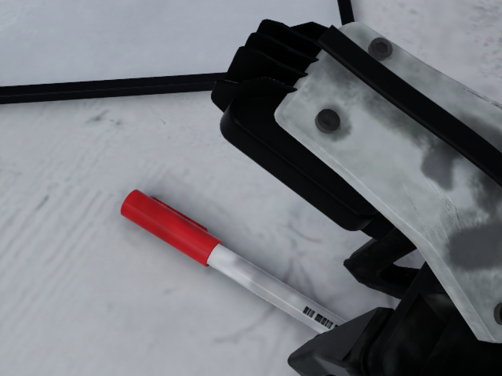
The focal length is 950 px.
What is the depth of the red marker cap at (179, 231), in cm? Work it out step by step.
Real size ≈ 4.2 cm
Endpoints: (125, 198), (212, 251)
Size in pixels = √((212 - 125)² + (251 - 198)²) = 102 px
Distance = focal length × real size / size in pixels = 950 × 4.2 / 102 = 39.1 cm
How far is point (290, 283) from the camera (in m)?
0.38
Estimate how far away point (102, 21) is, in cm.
43.7
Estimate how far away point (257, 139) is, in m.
0.24
